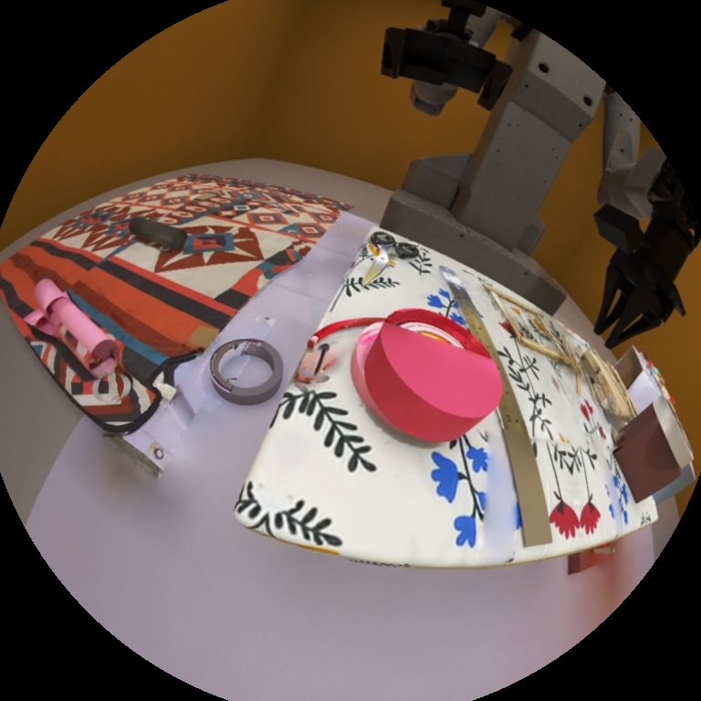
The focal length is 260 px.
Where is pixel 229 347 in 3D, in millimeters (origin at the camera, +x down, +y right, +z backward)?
(-5, -182, -356)

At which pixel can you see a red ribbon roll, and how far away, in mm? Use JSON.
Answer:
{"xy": [402, 365], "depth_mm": 106}

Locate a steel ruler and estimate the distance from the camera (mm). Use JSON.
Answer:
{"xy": [527, 489], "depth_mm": 114}

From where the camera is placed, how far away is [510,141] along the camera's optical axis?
35.1 cm

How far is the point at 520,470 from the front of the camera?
123 millimetres

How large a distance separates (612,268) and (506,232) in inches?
16.18

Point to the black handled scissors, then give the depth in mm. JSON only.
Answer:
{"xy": [377, 273], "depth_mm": 232}

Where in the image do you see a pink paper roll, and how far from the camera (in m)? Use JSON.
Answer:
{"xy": [84, 333], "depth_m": 0.224}

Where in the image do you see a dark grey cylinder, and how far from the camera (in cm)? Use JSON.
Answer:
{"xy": [162, 235], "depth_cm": 49.6}

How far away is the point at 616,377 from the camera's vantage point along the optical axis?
0.247 metres

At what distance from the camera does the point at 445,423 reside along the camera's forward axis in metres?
0.099

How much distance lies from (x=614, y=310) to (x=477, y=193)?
0.422 m

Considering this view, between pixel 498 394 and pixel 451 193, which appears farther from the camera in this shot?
pixel 451 193

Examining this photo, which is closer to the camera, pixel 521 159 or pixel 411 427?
pixel 411 427

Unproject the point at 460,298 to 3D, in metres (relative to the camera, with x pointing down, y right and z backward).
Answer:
(-0.057, 0.121, -0.259)

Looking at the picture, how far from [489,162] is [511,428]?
1.880 ft

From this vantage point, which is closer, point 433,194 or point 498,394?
point 498,394

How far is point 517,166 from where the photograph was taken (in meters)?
0.384

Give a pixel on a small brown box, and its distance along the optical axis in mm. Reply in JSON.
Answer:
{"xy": [621, 452], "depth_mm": 152}

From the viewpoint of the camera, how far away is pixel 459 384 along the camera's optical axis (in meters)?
0.108

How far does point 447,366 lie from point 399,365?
0.027m

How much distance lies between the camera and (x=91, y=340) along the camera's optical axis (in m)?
0.223

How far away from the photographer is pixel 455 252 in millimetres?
472
